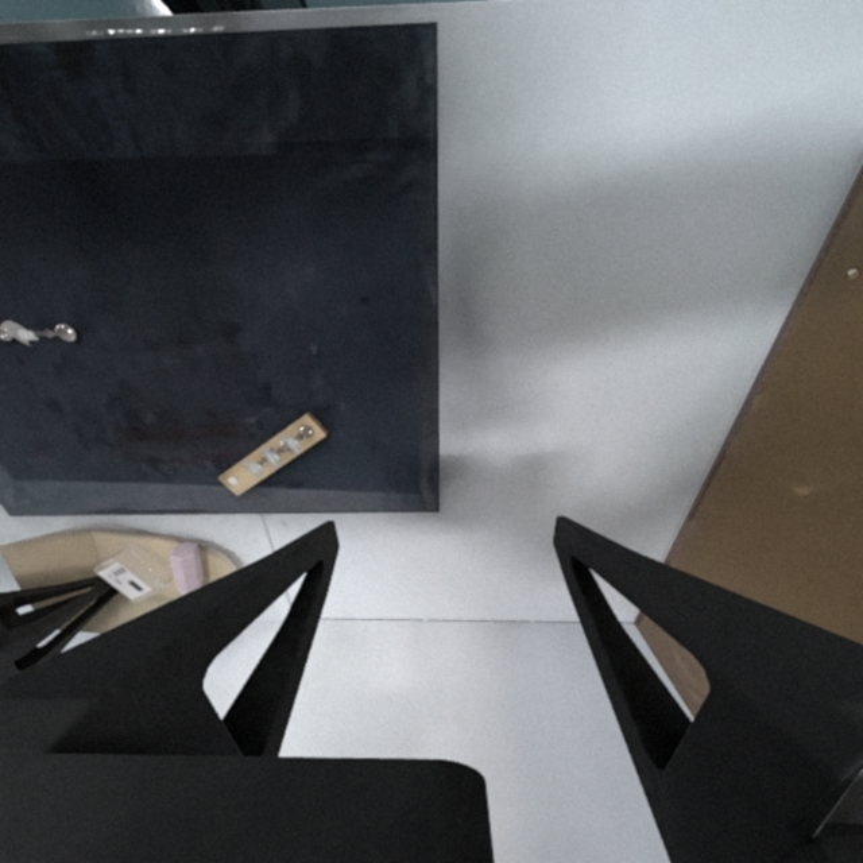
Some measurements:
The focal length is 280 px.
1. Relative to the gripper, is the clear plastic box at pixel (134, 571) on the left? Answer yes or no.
Yes
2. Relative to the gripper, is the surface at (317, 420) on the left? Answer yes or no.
Yes
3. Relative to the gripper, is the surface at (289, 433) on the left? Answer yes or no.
Yes
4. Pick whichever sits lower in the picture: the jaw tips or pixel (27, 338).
The jaw tips
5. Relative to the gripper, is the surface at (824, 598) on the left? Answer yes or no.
No
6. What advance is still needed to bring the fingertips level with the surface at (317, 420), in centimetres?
Roughly 13.2 centimetres
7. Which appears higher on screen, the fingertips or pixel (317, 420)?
Pixel (317, 420)
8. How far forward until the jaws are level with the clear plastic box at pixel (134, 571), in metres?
Roughly 0.113 metres
